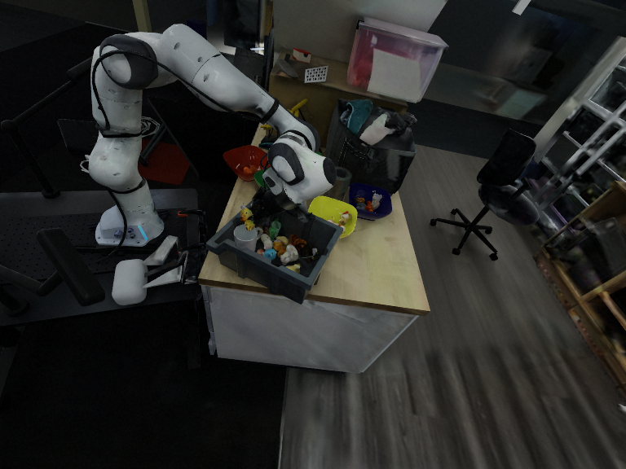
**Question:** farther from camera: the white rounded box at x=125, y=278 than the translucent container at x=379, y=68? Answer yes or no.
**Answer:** no

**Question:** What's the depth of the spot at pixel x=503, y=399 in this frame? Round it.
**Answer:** approx. 1.7 meters

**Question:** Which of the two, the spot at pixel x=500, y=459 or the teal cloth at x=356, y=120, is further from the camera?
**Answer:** the spot at pixel x=500, y=459

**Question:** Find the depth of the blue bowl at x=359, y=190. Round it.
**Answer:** approx. 1.3 meters

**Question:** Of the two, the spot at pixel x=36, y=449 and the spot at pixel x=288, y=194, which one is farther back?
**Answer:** the spot at pixel x=36, y=449

